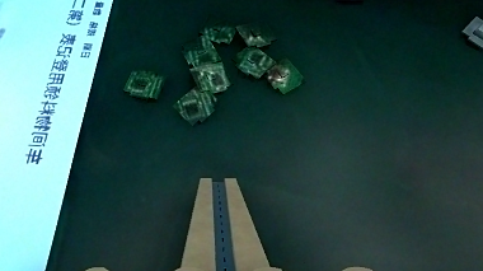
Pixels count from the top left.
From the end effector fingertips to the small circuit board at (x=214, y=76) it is 6.1 cm.
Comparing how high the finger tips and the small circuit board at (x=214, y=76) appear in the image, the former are lower.
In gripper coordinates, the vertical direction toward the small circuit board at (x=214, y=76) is up.
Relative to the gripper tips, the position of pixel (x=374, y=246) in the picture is lower.
